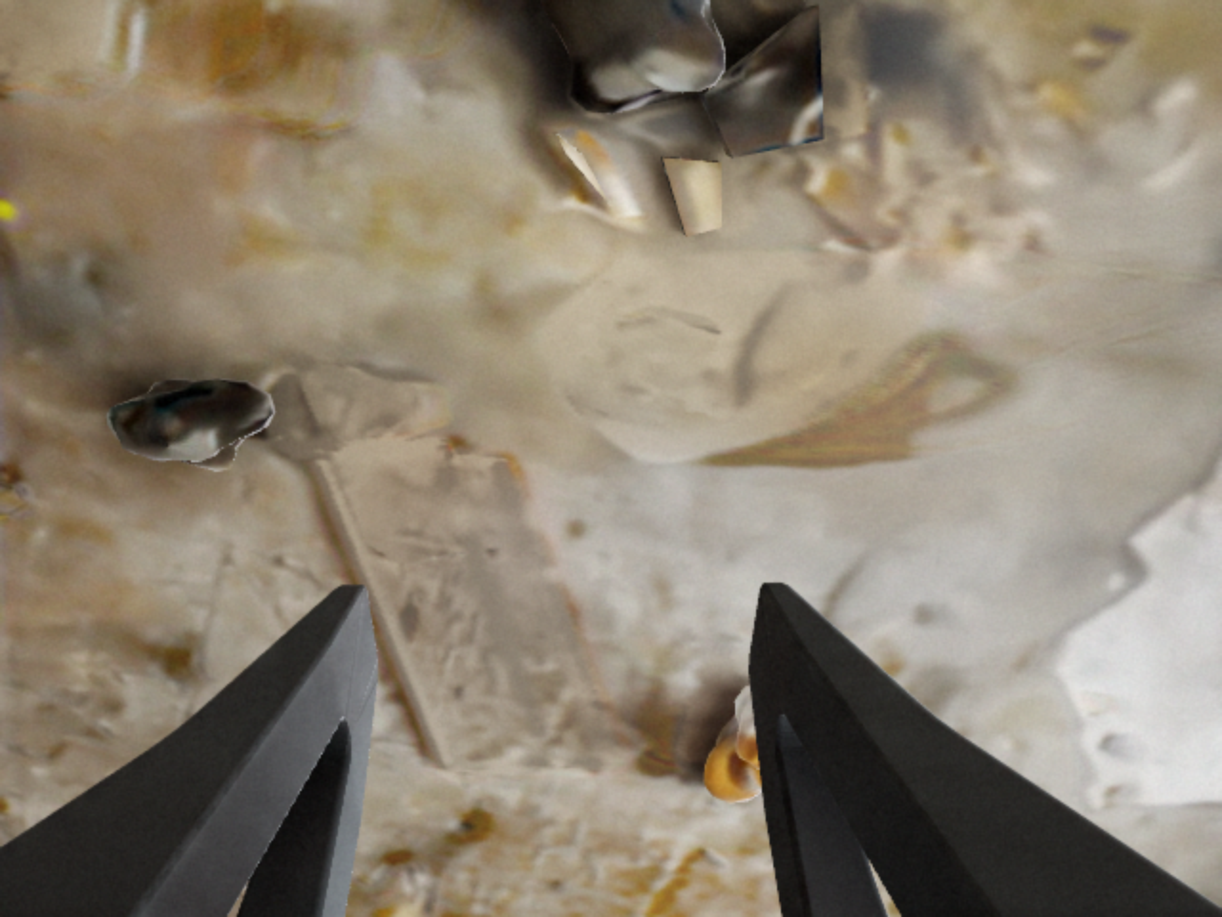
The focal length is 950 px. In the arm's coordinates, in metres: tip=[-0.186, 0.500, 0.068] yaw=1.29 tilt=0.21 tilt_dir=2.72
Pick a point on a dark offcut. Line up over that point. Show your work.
Dark offcut: pixel (753, 121)
Spot straight below the gripper: (550, 371)
Error right in the picture ≈ 0.038 m
Error up in the picture ≈ 0.052 m
Picture right, in the arm's axes = (cos(yaw), sin(yaw)) = (cos(1.29), sin(1.29)) = (0.277, 0.961)
Picture up, in the arm's axes = (-sin(yaw), cos(yaw)) = (-0.961, 0.277)
Move = error right × picture right + error up × picture up = 0.038 × (0.277, 0.961) + 0.052 × (-0.961, 0.277) = (-0.039, 0.051) m
New position = tip + move = (-0.186, 0.500) + (-0.039, 0.051) = (-0.225, 0.551) m
Distance to move = √((-0.039)² + 0.051²) = 0.064 m
Lined up before the move (within 0.02 m)? 0.064 ≥ 0.02, so no
